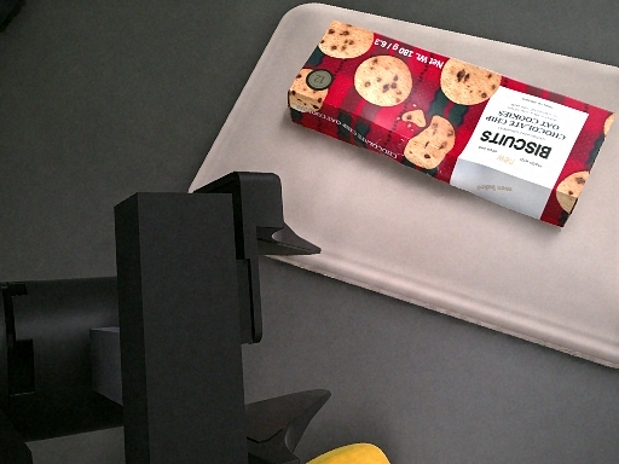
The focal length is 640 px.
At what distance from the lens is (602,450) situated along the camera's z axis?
1.367 feet

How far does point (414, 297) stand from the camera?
469mm

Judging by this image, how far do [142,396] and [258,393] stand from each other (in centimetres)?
30.7

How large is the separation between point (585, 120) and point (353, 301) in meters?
0.216

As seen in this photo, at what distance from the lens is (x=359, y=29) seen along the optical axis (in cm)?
52.8

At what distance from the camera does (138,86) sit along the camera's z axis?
0.596m

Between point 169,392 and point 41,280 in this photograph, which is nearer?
point 169,392

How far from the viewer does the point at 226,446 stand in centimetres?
16.0

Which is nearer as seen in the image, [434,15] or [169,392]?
[169,392]

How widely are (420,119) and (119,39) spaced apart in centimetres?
32.1

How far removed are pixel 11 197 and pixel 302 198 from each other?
10.10 inches

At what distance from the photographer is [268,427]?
0.879ft

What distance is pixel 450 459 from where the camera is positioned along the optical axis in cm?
42.2

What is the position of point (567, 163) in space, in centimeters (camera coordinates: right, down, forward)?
(18.2, -4.8, 44.9)

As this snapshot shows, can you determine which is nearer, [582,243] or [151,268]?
[151,268]

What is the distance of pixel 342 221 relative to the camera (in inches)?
19.27

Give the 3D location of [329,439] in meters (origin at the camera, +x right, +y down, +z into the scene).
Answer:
(0.014, 0.141, 0.434)

